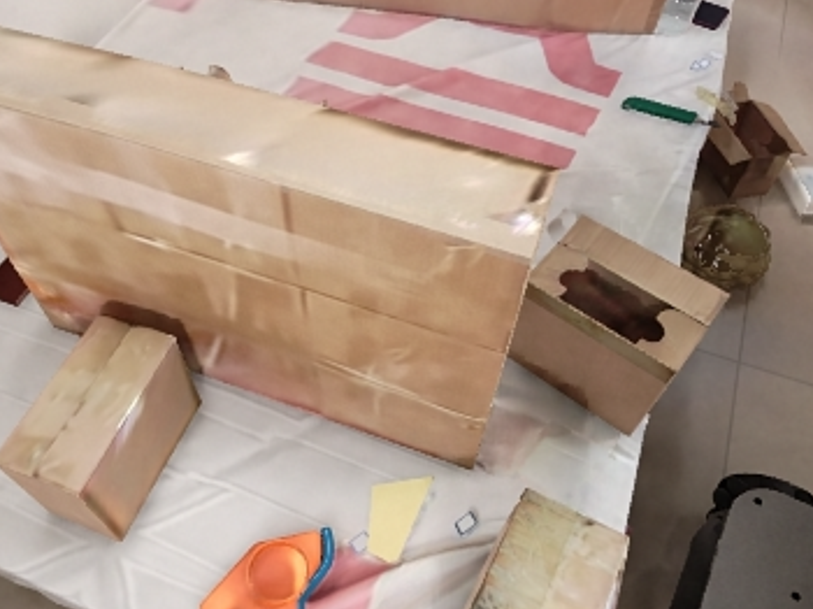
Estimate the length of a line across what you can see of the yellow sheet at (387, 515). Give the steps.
True span ~ 9.7 cm
Edges: (372, 552), (403, 481)
Span in the image = sqrt((403 - 372)**2 + (552 - 481)**2) = 77 px
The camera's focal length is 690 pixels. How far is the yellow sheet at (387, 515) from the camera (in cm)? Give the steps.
Distance from the camera = focal length * true span / span in the image = 690 * 9.7 / 77 = 86.9 cm
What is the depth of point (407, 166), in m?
0.593
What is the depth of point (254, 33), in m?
1.417
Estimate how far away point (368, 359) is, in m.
0.761
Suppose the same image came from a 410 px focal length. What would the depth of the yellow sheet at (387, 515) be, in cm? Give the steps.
Distance from the camera = focal length * true span / span in the image = 410 * 9.7 / 77 = 51.6 cm
